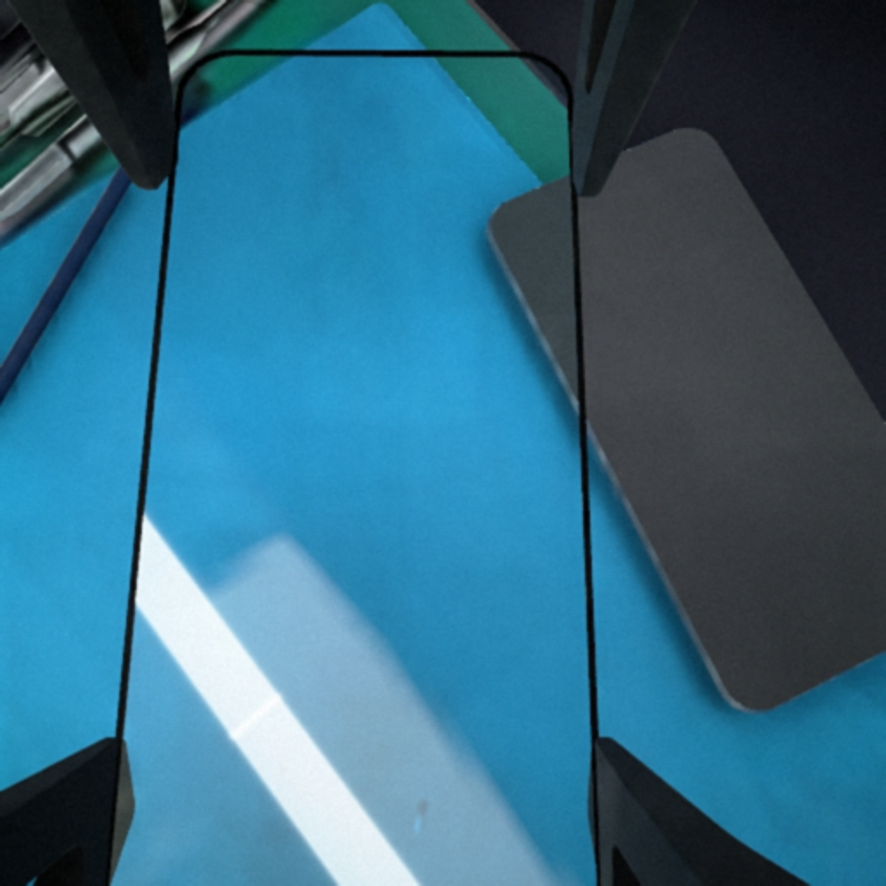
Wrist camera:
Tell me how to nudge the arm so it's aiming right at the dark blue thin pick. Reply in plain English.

Slide 10.2 cm to the left and 5.0 cm up.

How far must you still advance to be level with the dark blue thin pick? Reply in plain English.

10.1 cm more.

